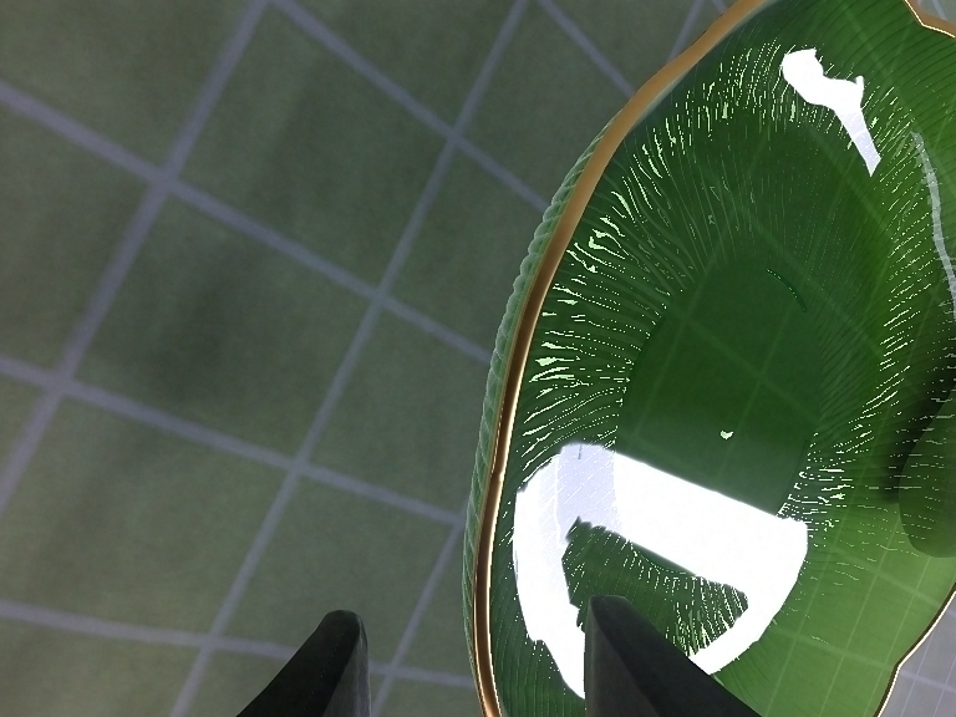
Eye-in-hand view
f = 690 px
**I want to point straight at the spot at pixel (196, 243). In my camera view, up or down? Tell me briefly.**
Go up.

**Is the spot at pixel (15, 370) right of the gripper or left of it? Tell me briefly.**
Looks like left.

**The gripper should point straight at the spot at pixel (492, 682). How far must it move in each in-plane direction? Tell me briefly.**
0.2cm to the right and 1.8cm down to line up with the spot at pixel (492, 682).

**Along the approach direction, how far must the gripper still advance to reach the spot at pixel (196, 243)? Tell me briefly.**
Approximately 3.1cm.

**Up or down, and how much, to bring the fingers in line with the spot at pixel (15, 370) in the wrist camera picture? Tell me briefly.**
Estimate: 4.3cm up.

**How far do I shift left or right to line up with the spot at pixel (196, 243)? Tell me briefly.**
Roughly 5.2cm to the left.

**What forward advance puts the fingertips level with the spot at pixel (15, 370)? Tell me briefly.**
1.5cm along the approach axis.

